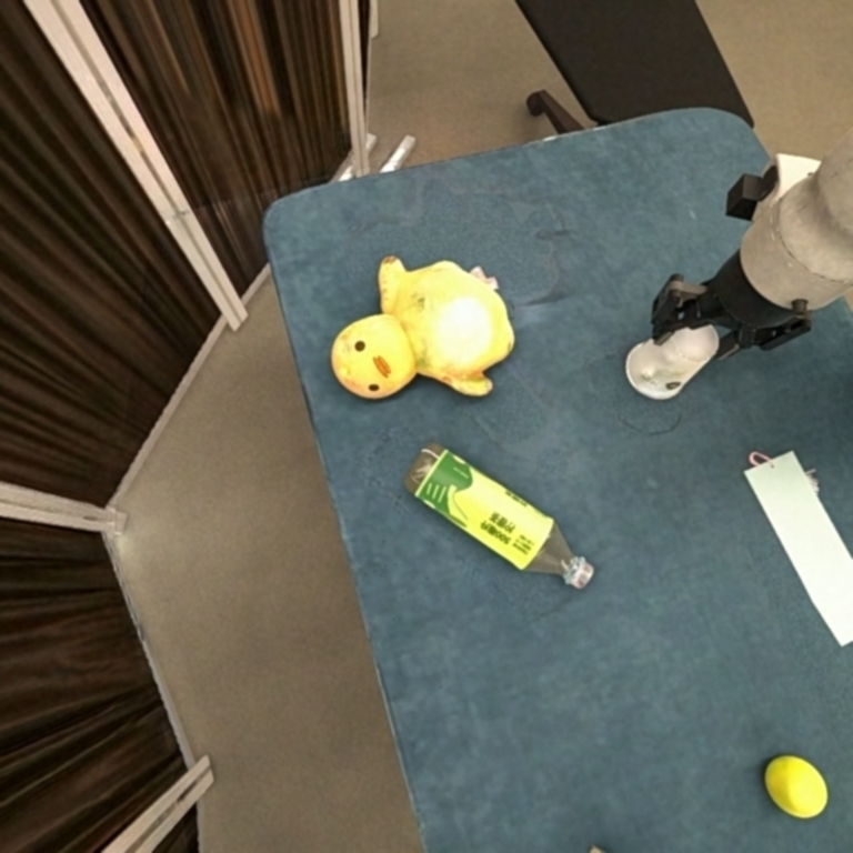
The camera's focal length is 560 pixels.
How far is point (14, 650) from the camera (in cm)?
79.1
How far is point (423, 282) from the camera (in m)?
0.599
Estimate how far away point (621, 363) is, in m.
0.695
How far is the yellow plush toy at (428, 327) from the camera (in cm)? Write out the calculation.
True size ~ 17.8 cm
Opposite edges: (347, 327), (510, 327)
Apparent size = 510 - 347 = 163 px
Distance from the camera = focal length * true size / apparent size = 560 * 17.8 / 163 = 61.2 cm
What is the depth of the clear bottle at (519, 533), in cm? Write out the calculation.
True size ~ 20.7 cm
Opposite edges: (413, 462), (579, 573)
Apparent size = sqrt((579 - 413)**2 + (573 - 462)**2) = 200 px
Distance from the camera = focal length * true size / apparent size = 560 * 20.7 / 200 = 58.0 cm
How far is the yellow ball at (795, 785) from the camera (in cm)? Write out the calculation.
True size ~ 5.0 cm
Opposite edges: (777, 805), (813, 768)
Apparent size = sqrt((813 - 777)**2 + (805 - 768)**2) = 52 px
Distance from the camera = focal length * true size / apparent size = 560 * 5.0 / 52 = 53.8 cm
